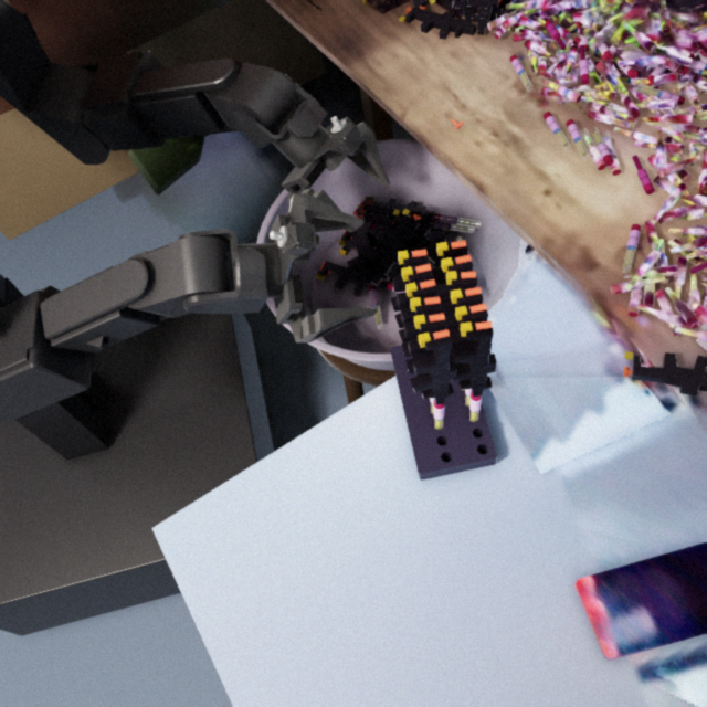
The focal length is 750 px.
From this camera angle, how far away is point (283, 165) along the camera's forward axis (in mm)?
1988

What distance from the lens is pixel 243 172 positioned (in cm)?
199.5

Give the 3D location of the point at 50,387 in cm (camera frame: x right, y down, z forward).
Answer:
(-33.4, 3.7, 83.0)

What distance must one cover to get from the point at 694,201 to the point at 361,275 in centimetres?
42.1

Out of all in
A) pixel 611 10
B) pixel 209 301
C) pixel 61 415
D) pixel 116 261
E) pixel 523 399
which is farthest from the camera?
pixel 116 261

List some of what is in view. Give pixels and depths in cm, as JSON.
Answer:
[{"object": "black toothed bar", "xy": [443, 23], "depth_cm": 106.2}, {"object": "toy", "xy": [421, 211], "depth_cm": 103.7}, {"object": "translucent sheet", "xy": [551, 415], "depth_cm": 77.7}]

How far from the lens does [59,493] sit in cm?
134.6

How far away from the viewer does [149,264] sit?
759 millimetres

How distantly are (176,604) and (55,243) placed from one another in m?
1.022

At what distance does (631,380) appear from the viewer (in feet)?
2.571

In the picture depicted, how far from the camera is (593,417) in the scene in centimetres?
77.0

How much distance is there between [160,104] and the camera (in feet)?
3.062

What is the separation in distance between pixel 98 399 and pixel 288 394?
416 mm

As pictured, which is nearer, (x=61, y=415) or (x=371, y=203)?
(x=371, y=203)

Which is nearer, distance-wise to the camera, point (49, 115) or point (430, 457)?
point (430, 457)

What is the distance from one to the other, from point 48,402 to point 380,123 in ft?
3.018

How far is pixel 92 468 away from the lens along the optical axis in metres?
1.360

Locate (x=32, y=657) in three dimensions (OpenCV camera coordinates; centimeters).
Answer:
(-61.9, 58.7, 145.2)
